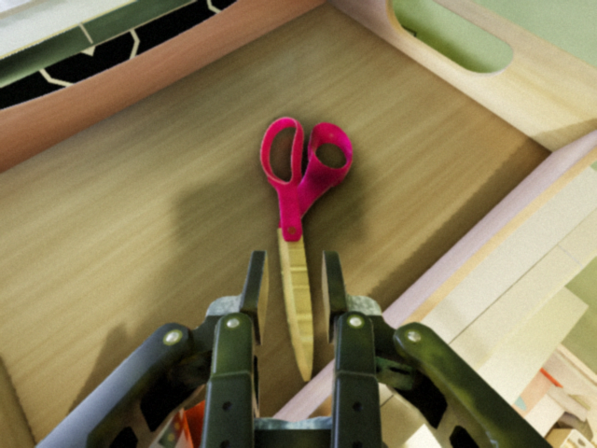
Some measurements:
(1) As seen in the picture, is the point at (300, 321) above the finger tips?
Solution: no
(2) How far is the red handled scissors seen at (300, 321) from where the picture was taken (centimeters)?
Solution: 22.2 cm
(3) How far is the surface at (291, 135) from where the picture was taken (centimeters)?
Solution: 30.0 cm
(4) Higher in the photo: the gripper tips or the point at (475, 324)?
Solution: the gripper tips
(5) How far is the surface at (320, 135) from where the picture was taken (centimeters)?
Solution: 28.5 cm
